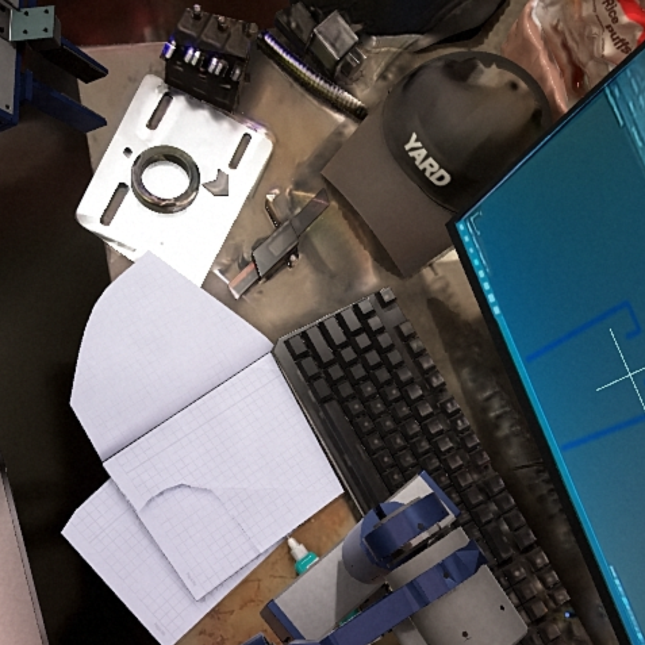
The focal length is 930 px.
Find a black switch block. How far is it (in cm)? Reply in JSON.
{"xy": [208, 61], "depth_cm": 92.8}
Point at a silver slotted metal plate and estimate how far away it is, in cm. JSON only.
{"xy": [214, 141], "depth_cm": 95.6}
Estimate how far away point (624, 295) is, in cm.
70.8
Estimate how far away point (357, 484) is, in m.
0.895
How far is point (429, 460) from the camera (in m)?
0.895
